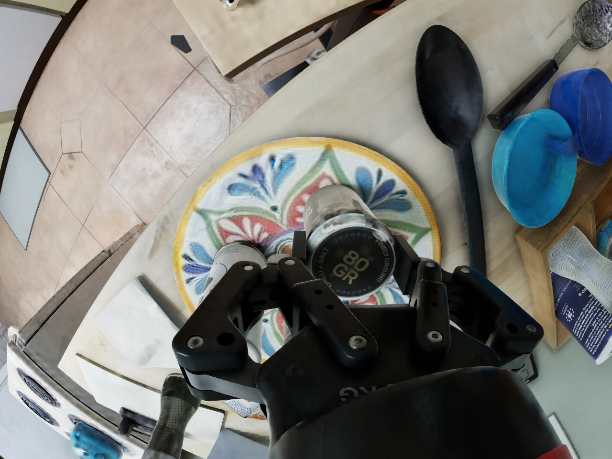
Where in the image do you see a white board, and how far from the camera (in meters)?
[118,396], 0.377 meters

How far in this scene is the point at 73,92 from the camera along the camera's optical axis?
919 millimetres

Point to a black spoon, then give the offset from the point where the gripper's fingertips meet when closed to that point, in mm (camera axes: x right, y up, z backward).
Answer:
(446, 84), offset (95, 134, -16)

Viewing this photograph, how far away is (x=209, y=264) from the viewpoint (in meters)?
0.245

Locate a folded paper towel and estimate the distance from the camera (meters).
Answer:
[138, 337], 0.293 meters

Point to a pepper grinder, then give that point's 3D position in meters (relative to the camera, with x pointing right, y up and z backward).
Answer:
[168, 422], at (-0.184, -0.257, -0.266)

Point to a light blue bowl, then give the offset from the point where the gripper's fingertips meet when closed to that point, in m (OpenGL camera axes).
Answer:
(517,153), offset (0.189, 0.087, -0.039)

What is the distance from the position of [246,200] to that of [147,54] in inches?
47.58

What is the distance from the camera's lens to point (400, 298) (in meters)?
0.266

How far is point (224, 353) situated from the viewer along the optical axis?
0.235ft

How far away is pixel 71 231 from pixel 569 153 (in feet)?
6.552

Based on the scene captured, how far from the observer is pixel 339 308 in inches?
3.45

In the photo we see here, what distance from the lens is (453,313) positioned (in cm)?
12.2

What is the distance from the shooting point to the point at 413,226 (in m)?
0.232

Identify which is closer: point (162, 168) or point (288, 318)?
point (288, 318)

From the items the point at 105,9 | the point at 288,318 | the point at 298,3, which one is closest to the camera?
the point at 288,318

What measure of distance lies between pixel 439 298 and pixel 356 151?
0.139 metres

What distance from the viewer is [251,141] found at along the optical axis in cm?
21.4

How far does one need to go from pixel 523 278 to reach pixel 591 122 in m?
0.230

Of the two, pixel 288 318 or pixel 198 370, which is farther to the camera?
pixel 288 318

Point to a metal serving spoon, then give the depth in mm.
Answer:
(541,73), 163 mm

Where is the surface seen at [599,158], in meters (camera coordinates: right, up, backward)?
(0.335, 0.080, -0.172)

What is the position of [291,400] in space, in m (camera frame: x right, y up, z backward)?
(-0.004, -0.044, -0.061)
